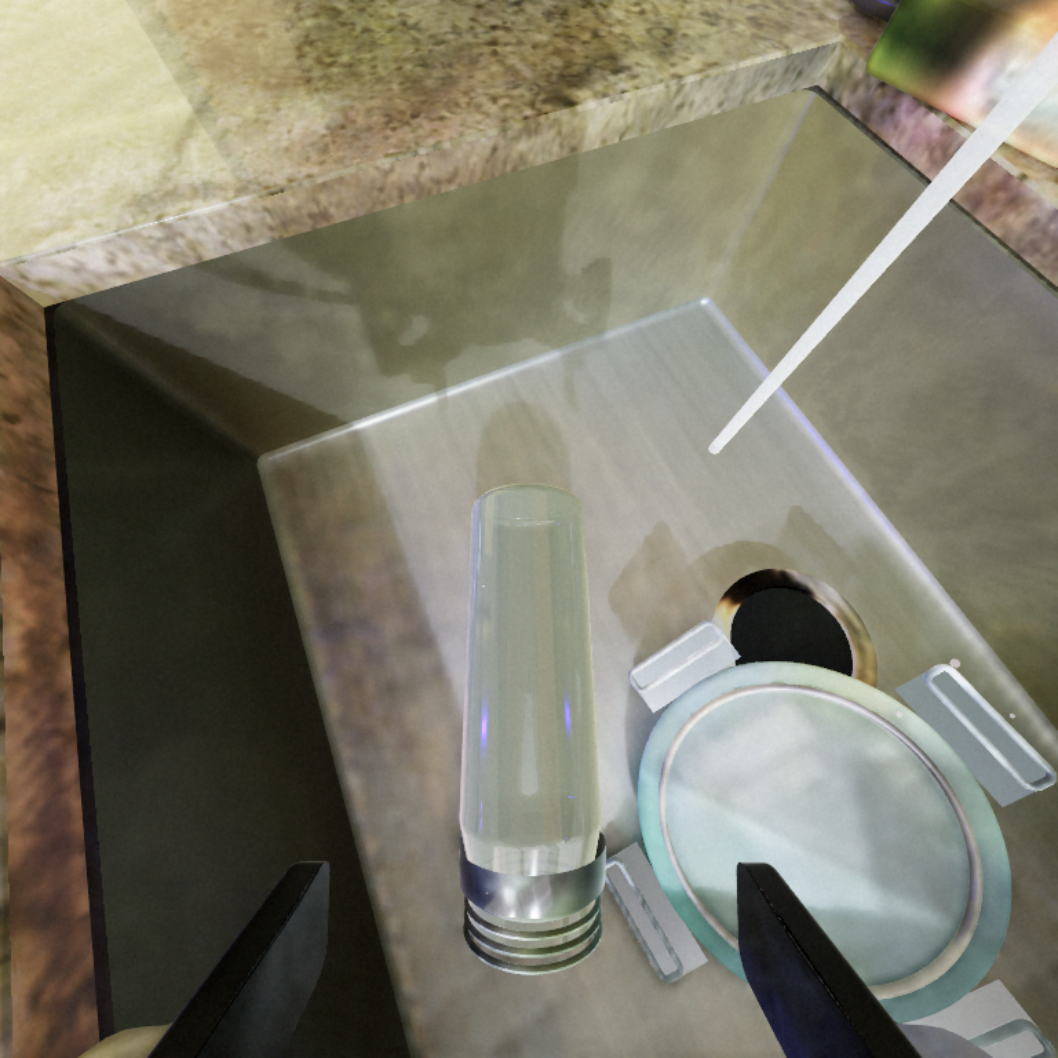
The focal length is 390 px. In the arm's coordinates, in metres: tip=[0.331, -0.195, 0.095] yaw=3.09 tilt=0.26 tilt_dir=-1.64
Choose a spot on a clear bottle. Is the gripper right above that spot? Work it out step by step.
Clear bottle: pixel (524, 802)
Where the gripper would land: (529, 774)
Offset right in the picture ~ -0.002 m
Offset up in the picture ~ -0.010 m
Picture right, in the arm's axes = (cos(yaw), sin(yaw)) = (cos(3.09), sin(3.09)) = (-0.999, 0.052)
Picture up, in the arm's axes = (-sin(yaw), cos(yaw)) = (-0.052, -0.999)
Move = offset right * picture right + offset up * picture up = -0.002 * (-0.999, 0.052) + (-0.010) * (-0.052, -0.999) = (0.003, 0.010) m
Target = tip + move = (0.331, -0.195) + (0.003, 0.010) = (0.334, -0.185) m
Length of the move = sqrt(0.003**2 + 0.010**2) = 0.010 m
Lined up (within 0.02 m)? 0.010 < 0.02, so yes
